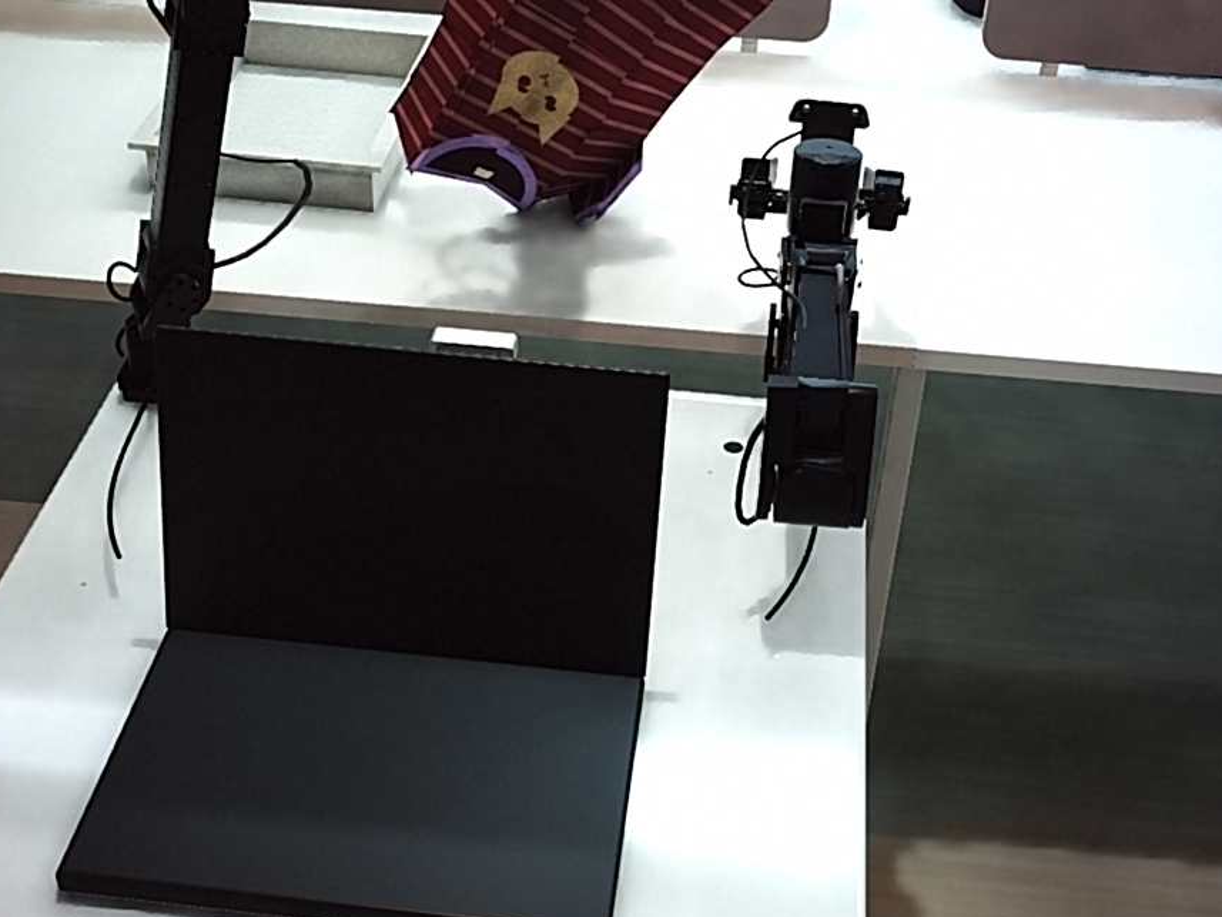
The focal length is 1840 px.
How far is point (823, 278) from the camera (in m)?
1.564
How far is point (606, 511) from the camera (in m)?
1.370
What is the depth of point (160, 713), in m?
1.374
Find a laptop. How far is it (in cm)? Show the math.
Position in the image: (501, 631)
Edge pixels: (165, 609), (647, 664)
Apparent span = √((647 − 165)² + (664 − 609)²) = 485 px
Actual span ≈ 37.9 cm
Depth = focal length × actual span ÷ apparent span = 1840 × 37.9 ÷ 485 = 143.8 cm
